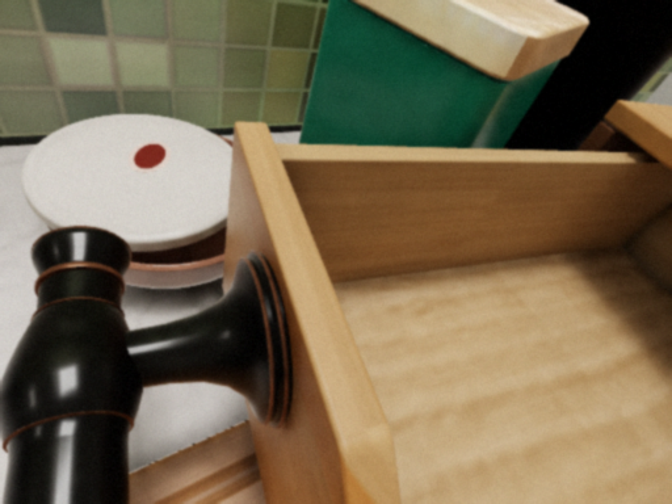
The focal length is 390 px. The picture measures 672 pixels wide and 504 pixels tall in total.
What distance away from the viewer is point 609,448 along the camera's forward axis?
0.178 metres

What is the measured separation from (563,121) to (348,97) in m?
0.177

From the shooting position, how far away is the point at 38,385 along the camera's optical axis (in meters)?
0.080

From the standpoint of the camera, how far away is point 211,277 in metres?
0.202

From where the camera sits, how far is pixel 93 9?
0.223 meters

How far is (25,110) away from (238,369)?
25.2 cm

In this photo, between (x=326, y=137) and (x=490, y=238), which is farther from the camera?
(x=326, y=137)

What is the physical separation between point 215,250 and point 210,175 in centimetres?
4.5

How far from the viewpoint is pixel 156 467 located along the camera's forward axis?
144 millimetres

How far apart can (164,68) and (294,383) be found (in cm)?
25.4

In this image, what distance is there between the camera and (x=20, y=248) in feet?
0.673

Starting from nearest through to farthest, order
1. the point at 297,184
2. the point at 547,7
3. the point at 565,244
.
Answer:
the point at 297,184 < the point at 547,7 < the point at 565,244

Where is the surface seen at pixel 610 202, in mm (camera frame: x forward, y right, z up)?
(238, 168, 30)

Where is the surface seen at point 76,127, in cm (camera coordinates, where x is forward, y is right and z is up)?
(21.4, -14.2, 6.8)

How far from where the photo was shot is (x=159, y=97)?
276 mm

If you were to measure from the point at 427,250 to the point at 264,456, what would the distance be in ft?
0.413

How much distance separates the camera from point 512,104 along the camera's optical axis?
20.6 centimetres

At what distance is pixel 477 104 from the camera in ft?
0.580

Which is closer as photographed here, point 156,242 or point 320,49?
point 156,242

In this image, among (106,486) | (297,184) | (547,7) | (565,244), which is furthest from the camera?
(565,244)

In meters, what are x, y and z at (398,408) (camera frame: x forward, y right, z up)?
(0.165, 0.026, -0.067)

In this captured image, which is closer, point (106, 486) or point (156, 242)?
point (106, 486)

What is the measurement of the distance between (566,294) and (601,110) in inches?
5.67
